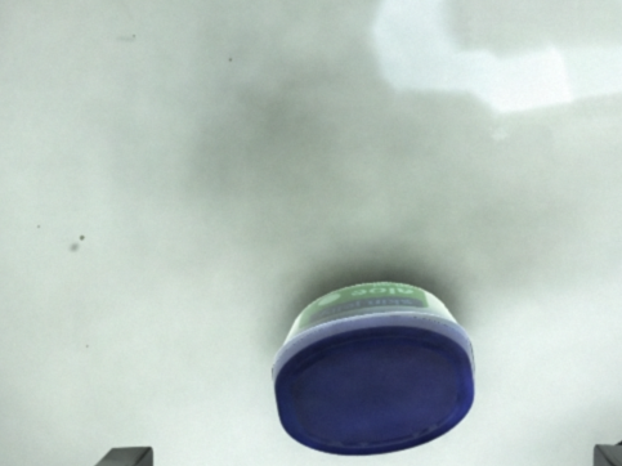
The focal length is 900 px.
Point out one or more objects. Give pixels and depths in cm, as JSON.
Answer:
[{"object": "small purple-capped container", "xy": [392, 340], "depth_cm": 23.6}]

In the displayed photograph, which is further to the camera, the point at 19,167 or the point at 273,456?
the point at 273,456

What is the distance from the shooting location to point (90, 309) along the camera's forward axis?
0.28 metres

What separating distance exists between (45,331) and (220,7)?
0.11m

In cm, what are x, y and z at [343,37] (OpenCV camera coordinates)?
(1.0, -6.0, 27.6)

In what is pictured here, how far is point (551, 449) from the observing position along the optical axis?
301 millimetres

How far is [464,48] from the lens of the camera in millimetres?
274

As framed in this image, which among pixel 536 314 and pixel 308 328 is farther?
pixel 536 314

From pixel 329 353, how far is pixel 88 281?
3.41 inches

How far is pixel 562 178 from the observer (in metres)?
0.28

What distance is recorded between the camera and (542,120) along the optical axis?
0.904 ft

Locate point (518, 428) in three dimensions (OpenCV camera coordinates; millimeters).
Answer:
(70, 66, 300)

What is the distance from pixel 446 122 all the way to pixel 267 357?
0.10 meters

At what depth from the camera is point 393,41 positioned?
275 millimetres

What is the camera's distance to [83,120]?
271mm

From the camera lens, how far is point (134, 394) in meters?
0.29

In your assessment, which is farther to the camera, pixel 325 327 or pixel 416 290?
pixel 416 290

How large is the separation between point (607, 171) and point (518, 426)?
0.09 meters
